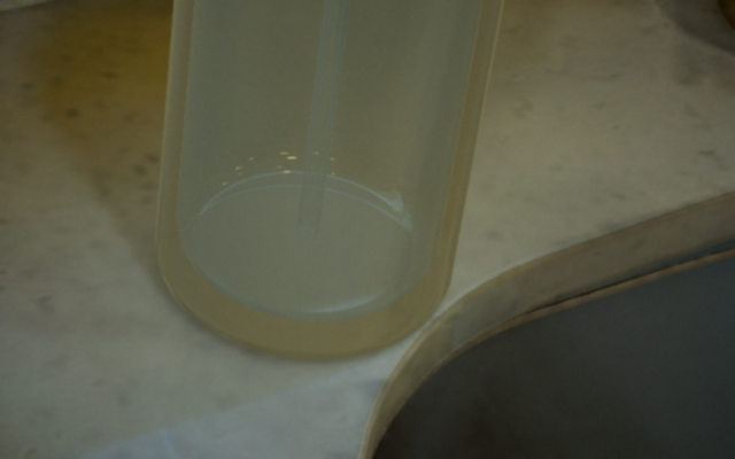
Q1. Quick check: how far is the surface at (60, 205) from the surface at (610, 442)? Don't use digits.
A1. One hundred sixty-eight millimetres.

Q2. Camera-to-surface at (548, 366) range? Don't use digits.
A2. Six hundred six millimetres.

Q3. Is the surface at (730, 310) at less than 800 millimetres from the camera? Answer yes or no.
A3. Yes.

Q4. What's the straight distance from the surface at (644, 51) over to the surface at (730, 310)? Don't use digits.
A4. Seventy millimetres.

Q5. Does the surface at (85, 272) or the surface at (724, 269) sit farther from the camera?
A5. The surface at (724, 269).

